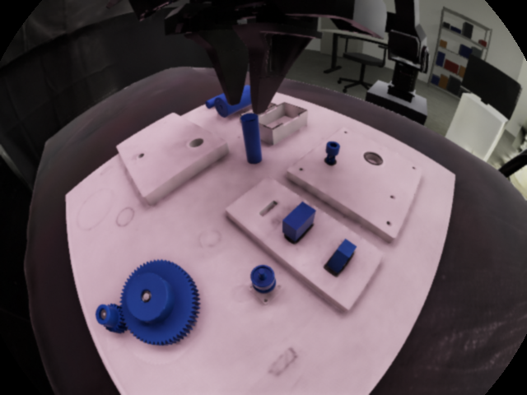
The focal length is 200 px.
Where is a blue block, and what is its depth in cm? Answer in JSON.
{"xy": [296, 226], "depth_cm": 12.5}
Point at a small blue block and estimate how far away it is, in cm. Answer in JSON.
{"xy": [346, 253], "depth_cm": 11.0}
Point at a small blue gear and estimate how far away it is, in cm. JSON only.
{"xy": [112, 316], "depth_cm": 9.4}
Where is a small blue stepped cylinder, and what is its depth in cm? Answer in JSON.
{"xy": [261, 276], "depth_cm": 10.2}
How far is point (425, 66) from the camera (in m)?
0.26
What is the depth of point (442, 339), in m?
0.08
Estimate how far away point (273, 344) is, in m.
0.10
